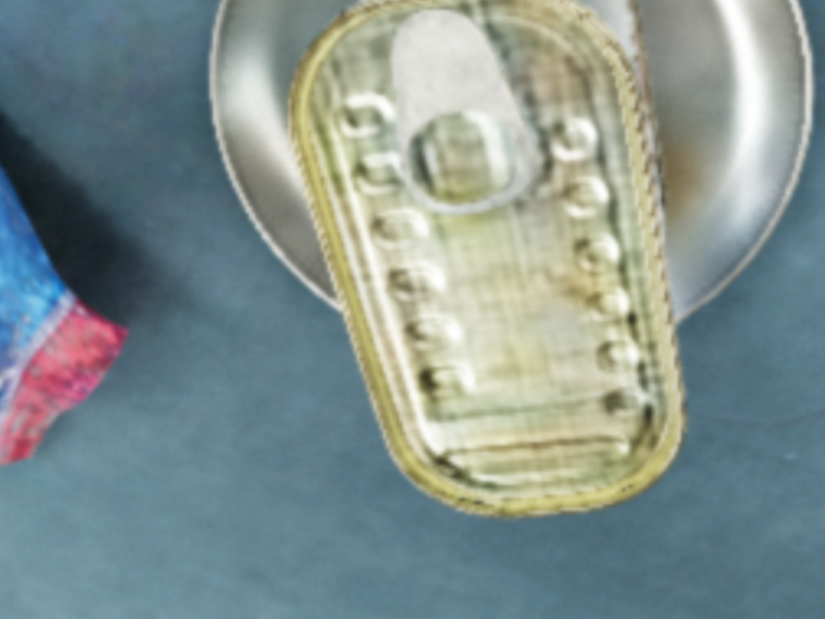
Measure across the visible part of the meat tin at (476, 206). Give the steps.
Actual size ≈ 5.5 cm
Opposite edges: (314, 231), (664, 178)
Size in pixels = √((664 − 314)² + (231 − 178)²) = 354 px
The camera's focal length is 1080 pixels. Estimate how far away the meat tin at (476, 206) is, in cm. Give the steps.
Depth = focal length × actual size ÷ size in pixels = 1080 × 5.5 ÷ 354 = 16.8 cm
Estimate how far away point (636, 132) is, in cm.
15.6
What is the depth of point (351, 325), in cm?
17.5
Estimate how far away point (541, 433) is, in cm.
18.9
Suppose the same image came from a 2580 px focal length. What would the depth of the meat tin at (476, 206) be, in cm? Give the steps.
Depth = focal length × actual size ÷ size in pixels = 2580 × 5.5 ÷ 354 = 40.1 cm
